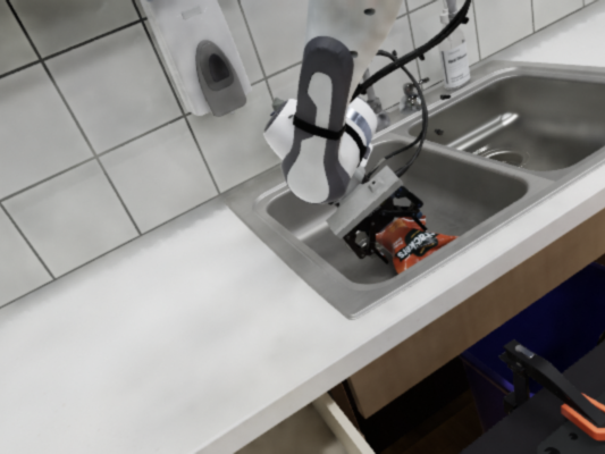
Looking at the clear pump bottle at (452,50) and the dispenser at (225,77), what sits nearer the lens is the dispenser.
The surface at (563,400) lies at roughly 44 cm from the camera.
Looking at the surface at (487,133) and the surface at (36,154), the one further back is the surface at (487,133).
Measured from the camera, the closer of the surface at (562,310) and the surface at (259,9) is the surface at (259,9).
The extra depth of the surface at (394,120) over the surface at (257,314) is 45 cm.
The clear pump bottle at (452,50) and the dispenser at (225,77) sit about 58 cm from each other.
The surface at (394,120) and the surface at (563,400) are 85 cm apart.
